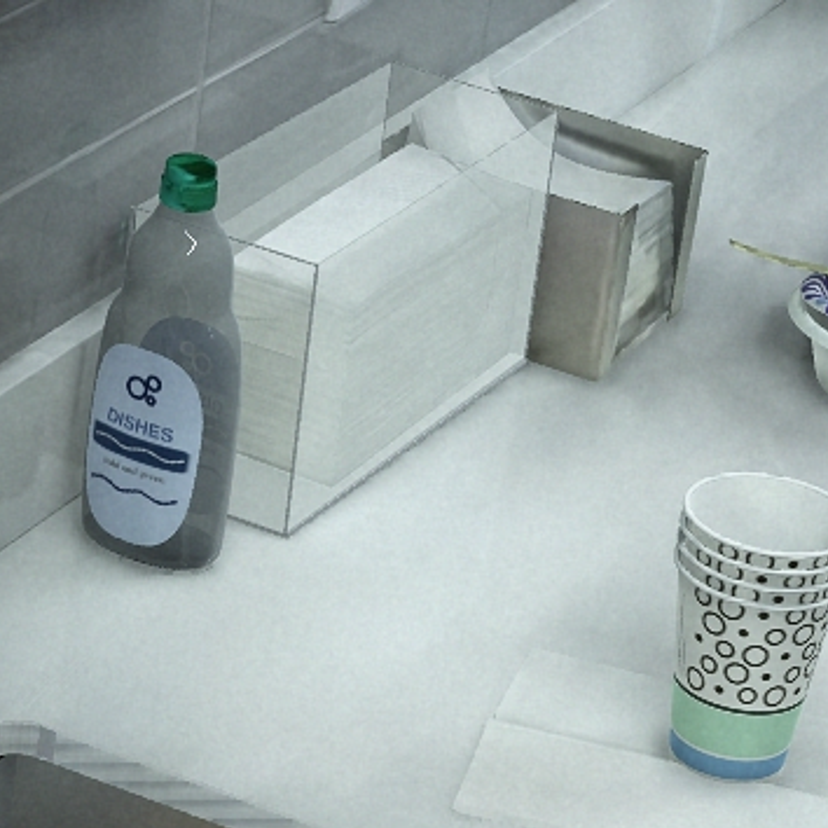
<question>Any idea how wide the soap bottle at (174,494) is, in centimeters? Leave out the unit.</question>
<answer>8</answer>
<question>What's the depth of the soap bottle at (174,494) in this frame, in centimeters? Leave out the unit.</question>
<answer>226</answer>
